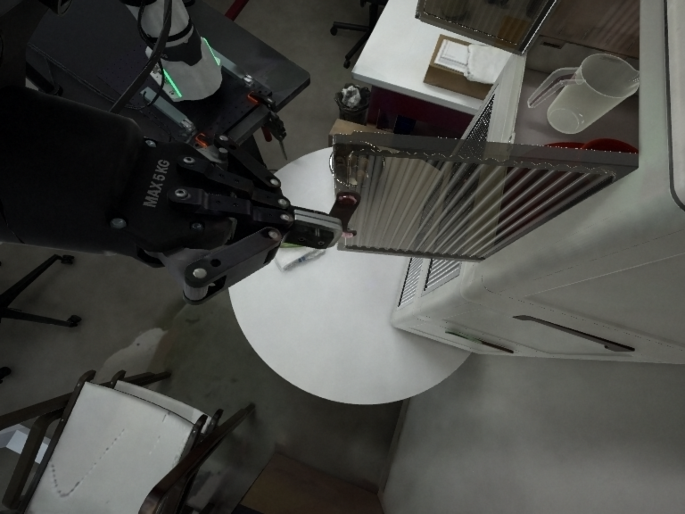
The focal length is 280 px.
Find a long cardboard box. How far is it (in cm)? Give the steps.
Pixel: (446, 76)
Endpoints: (455, 91), (470, 42)
Size in the image = sqrt((470 - 455)**2 + (91 - 42)**2) = 51 px
Physical size ~ 20.1 cm
Distance from the camera = focal length * physical size / size in the image = 280 * 20.1 / 51 = 110.4 cm
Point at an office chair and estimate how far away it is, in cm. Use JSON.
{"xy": [59, 322], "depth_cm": 149.0}
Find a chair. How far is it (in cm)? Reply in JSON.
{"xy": [93, 451], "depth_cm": 94.8}
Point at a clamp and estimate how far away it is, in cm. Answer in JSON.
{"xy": [274, 126], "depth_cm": 91.6}
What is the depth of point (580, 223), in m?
0.20
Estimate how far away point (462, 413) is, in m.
0.90
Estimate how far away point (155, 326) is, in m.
1.60
